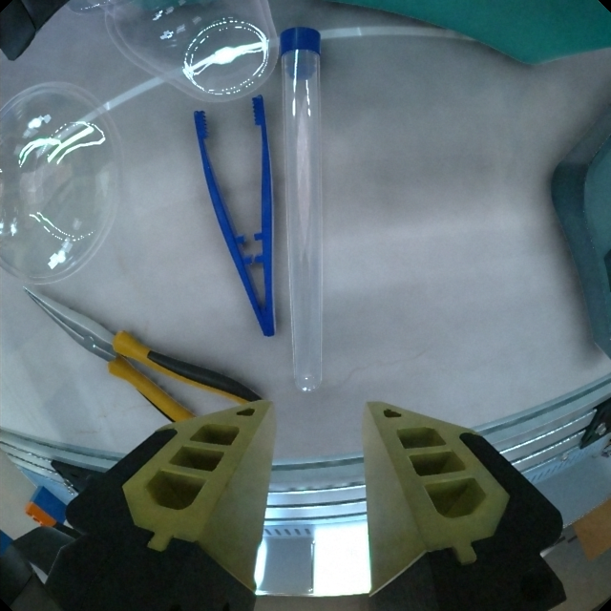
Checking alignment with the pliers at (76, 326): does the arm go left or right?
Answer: left
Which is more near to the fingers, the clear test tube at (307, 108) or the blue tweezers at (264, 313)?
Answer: blue tweezers
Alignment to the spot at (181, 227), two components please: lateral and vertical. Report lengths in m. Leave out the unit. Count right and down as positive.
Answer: -0.061, -0.052
